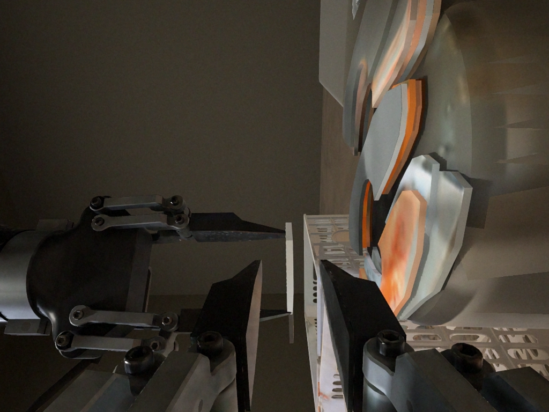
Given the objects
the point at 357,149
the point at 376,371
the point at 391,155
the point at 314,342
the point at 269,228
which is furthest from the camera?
the point at 314,342

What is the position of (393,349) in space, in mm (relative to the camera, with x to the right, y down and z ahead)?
(23, 27, 66)

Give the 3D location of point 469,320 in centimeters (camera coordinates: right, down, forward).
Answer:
(9.9, 5.8, 17.5)

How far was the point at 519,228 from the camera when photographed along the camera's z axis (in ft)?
0.441

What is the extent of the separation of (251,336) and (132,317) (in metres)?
0.114

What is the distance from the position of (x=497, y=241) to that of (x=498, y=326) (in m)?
0.081

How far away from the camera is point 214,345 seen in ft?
0.221

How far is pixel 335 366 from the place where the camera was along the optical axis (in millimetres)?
526

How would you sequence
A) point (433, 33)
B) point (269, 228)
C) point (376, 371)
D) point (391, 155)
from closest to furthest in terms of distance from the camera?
point (376, 371), point (433, 33), point (391, 155), point (269, 228)

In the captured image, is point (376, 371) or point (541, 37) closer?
point (376, 371)

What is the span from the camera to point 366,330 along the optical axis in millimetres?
78

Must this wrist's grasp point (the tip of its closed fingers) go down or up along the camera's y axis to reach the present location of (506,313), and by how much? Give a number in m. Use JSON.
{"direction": "down", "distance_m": 0.027}

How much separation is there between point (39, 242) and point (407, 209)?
0.652ft

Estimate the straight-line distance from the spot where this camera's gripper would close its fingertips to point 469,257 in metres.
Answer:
0.074

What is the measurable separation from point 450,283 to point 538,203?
0.155 ft

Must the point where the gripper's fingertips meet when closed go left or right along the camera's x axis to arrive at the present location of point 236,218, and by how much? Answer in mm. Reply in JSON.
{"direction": "left", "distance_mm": 29}

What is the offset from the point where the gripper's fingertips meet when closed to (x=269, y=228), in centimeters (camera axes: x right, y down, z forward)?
(-1.0, -1.0, 7.2)

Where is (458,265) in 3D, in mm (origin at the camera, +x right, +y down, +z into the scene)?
(78, 25, 147)

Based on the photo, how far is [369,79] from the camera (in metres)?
0.219

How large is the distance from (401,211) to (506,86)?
2.80 inches

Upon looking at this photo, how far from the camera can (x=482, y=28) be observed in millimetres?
139

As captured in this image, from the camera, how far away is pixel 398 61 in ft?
0.559

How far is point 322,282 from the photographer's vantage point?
0.417 feet

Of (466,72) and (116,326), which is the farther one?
(116,326)

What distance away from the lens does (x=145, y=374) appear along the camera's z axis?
0.209 ft

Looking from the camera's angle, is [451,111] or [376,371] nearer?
[376,371]

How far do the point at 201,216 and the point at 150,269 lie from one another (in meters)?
0.096
